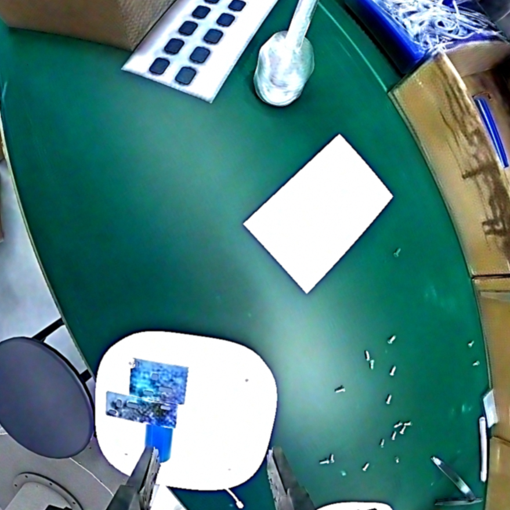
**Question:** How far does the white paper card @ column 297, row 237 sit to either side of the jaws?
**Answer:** 5 cm right, roughly.

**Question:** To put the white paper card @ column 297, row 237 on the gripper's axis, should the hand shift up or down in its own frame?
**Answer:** In gripper coordinates, pointing straight at the white paper card @ column 297, row 237 requires the gripper to move up.

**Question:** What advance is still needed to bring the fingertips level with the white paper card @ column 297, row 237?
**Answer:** 5 cm forward.

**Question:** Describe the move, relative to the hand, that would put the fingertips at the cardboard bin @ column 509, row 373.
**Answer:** To get to the cardboard bin @ column 509, row 373: 26 cm right, 0 cm up and 3 cm forward.

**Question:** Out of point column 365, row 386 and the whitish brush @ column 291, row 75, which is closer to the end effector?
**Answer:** Point column 365, row 386 is nearer.

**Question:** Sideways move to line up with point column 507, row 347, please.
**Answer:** It's 25 cm right.

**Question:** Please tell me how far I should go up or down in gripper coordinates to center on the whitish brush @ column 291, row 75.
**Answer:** In gripper coordinates, the vertical correction needed to align with the whitish brush @ column 291, row 75 is 21 cm up.

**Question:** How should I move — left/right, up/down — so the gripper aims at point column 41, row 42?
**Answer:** Approximately 16 cm left and 30 cm up.

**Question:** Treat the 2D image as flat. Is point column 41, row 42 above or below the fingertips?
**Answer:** Point column 41, row 42 appears above the fingertips in the 2D image.

